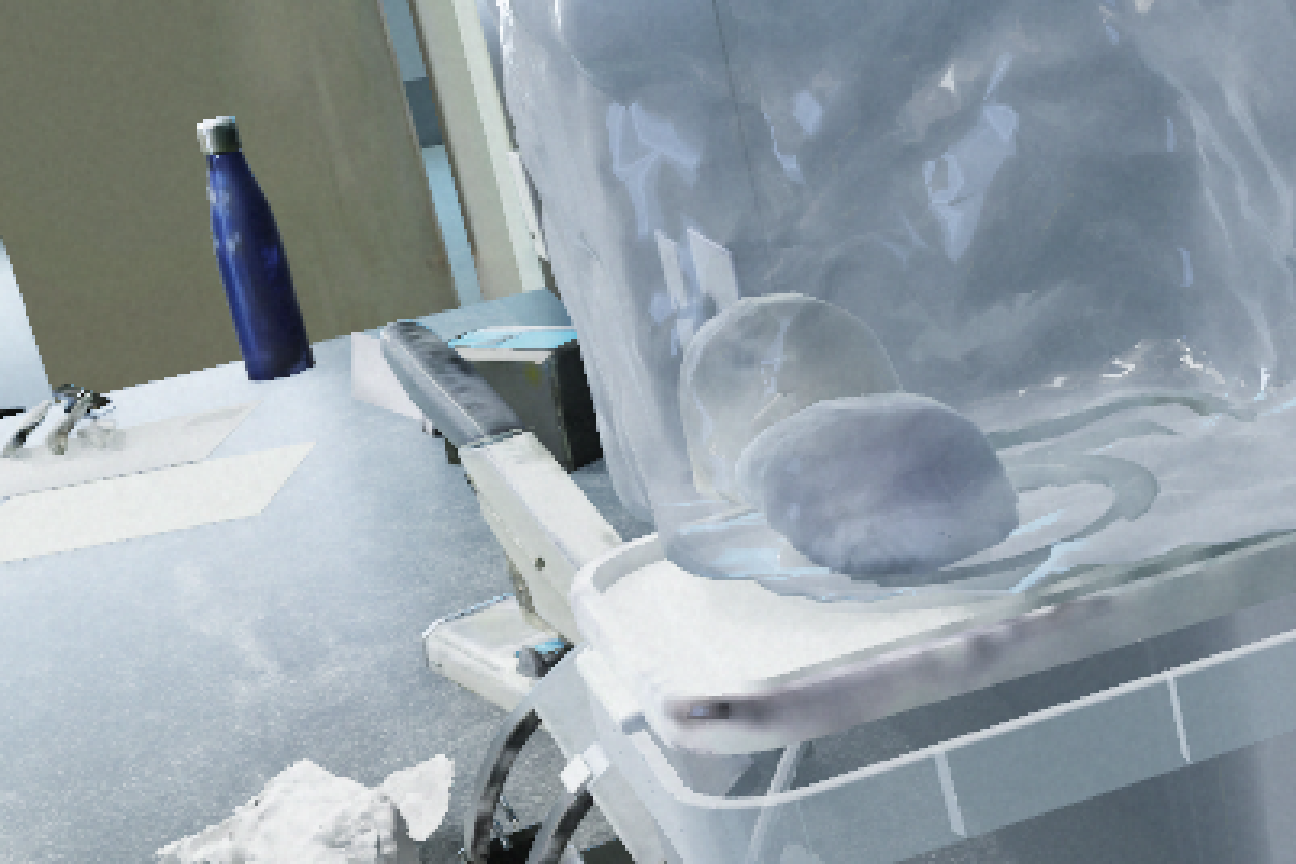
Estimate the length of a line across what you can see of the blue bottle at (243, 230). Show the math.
Real span ≈ 26.5 cm
Edges: (214, 119), (283, 376)
Span in the image = sqrt((283 - 214)^2 + (376 - 119)^2) = 266 px
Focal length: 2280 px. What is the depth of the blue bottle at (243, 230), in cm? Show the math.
Distance from the camera = focal length * real span / span in the image = 2280 * 26.5 / 266 = 227.1 cm
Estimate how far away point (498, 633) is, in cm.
139.3
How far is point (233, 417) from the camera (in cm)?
221.3
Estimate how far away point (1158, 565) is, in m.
0.647
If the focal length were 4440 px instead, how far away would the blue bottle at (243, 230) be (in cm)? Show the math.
Distance from the camera = focal length * real span / span in the image = 4440 * 26.5 / 266 = 442.3 cm
